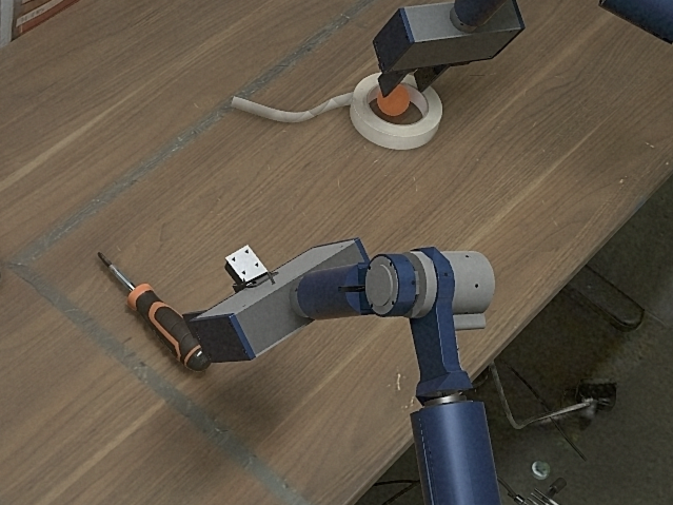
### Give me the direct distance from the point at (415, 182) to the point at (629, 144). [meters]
0.31 m

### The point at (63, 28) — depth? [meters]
1.73 m

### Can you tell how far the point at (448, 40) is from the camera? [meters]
1.52 m

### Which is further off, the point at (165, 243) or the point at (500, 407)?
The point at (500, 407)

